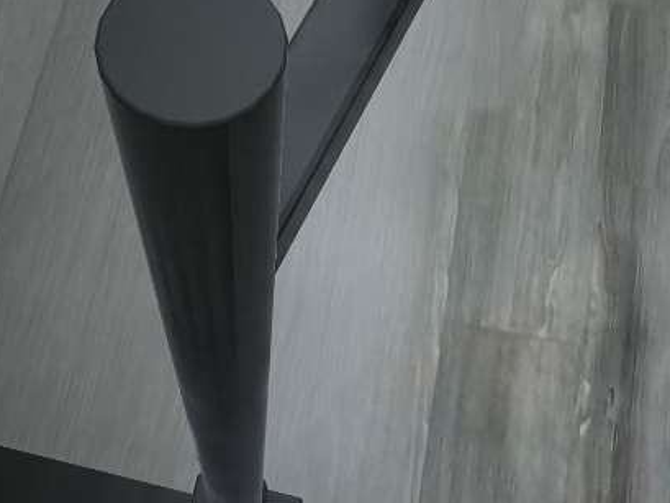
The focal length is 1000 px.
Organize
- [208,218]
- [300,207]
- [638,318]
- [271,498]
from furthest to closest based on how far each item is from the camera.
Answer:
[638,318], [271,498], [300,207], [208,218]

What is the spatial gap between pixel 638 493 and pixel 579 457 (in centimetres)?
10.1

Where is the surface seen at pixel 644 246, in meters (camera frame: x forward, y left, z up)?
(1.645, -0.510, 0.008)

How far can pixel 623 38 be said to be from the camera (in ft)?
5.942

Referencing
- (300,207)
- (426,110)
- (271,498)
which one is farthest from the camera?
(426,110)

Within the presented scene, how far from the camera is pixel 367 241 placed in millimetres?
1613

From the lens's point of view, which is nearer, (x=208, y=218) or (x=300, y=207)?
(x=208, y=218)

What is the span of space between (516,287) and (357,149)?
348 millimetres

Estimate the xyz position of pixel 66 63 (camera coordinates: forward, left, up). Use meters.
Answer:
(1.706, 0.448, 0.313)

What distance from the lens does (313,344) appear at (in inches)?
60.47

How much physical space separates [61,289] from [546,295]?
2.487 feet

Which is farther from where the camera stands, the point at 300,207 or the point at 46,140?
the point at 46,140

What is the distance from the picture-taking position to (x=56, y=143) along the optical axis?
1.644m

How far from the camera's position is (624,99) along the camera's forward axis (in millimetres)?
1759

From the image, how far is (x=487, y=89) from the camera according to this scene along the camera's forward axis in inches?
68.75

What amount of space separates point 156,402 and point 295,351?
221mm

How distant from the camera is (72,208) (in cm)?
159.9

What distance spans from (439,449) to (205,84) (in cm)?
137.5

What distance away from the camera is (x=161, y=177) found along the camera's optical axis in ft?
0.567

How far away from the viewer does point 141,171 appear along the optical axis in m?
0.175

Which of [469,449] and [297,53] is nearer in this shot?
[297,53]

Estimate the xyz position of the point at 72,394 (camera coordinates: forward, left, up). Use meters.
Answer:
(1.479, 0.386, -0.210)

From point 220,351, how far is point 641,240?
149.2cm
